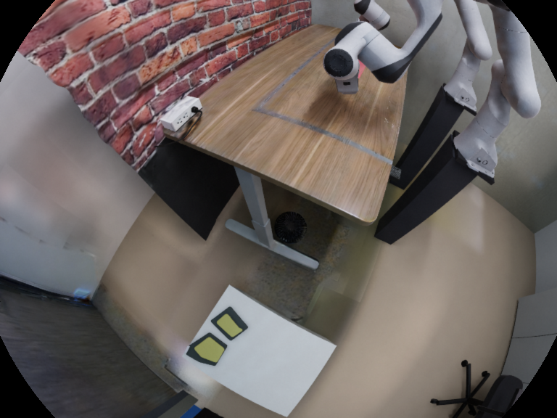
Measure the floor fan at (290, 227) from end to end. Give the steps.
Real span ≈ 20.5 cm
Opposite edges: (279, 216), (302, 239)
Span in pixels = √((302 − 279)² + (239 − 216)²) = 33 px
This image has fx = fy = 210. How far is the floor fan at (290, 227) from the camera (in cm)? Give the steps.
Distance = focal length × real span ÷ span in pixels = 210 × 20.5 ÷ 33 = 130.5 cm
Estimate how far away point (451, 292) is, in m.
1.104
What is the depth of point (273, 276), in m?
1.252
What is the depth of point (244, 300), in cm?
96.5
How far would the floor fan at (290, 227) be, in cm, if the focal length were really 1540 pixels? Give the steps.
Distance = focal length × real span ÷ span in pixels = 1540 × 20.5 ÷ 33 = 956.7 cm
